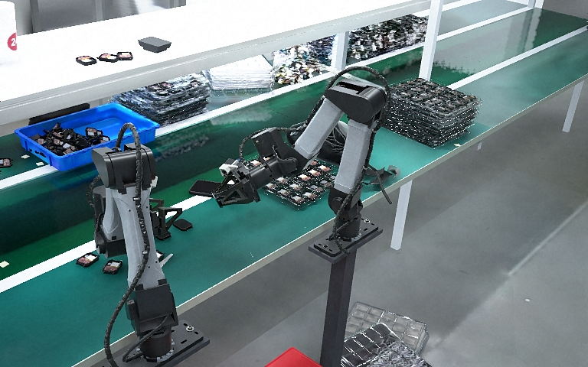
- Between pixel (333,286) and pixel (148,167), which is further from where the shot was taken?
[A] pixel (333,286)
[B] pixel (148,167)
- A
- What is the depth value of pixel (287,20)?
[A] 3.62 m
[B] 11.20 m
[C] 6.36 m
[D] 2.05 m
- D
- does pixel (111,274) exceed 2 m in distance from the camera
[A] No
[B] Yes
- A
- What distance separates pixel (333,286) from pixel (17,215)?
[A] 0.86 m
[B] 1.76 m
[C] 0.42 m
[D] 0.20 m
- A
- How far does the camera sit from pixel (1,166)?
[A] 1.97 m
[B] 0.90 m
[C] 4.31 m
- A
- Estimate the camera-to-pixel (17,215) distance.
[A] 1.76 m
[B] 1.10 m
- A
